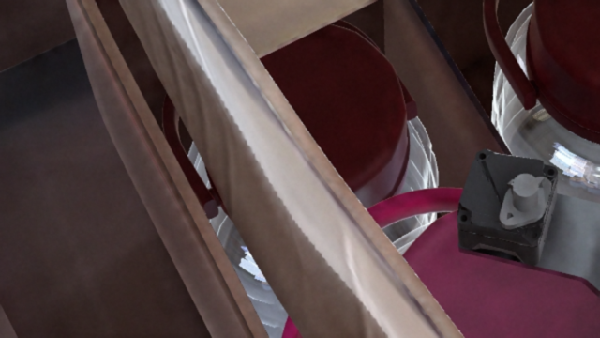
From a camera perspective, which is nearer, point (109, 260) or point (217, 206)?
point (217, 206)

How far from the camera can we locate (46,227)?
0.996 m

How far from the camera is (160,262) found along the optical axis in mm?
985

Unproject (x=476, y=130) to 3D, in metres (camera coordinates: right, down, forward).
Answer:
(0.076, -0.016, 0.830)

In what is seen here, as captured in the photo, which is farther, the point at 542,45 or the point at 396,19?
the point at 396,19

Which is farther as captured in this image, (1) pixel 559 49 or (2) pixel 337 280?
(1) pixel 559 49

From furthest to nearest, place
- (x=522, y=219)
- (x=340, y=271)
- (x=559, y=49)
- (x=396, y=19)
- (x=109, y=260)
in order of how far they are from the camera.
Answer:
(x=109, y=260), (x=396, y=19), (x=559, y=49), (x=522, y=219), (x=340, y=271)

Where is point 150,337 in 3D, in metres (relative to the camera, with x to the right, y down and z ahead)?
(-0.075, 0.085, 0.969)

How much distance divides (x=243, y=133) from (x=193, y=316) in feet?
1.707

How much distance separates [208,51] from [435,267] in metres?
0.270

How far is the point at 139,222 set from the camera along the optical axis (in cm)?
99.5

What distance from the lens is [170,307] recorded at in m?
0.975

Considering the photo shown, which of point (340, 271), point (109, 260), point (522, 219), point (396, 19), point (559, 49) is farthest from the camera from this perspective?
point (109, 260)

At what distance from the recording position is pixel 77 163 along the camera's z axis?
1.010m

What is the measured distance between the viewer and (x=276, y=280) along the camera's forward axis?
0.536 metres

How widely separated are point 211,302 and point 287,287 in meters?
0.216

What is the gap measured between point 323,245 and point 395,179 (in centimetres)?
37.4

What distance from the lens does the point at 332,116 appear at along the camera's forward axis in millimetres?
794

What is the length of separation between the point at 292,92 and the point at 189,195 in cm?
24.9

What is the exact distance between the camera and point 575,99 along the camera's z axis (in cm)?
81.0

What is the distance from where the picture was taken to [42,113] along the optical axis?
1.023 metres

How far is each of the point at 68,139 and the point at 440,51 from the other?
0.264 m

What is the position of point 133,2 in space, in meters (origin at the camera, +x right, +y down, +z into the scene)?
(-0.046, -0.046, 0.534)
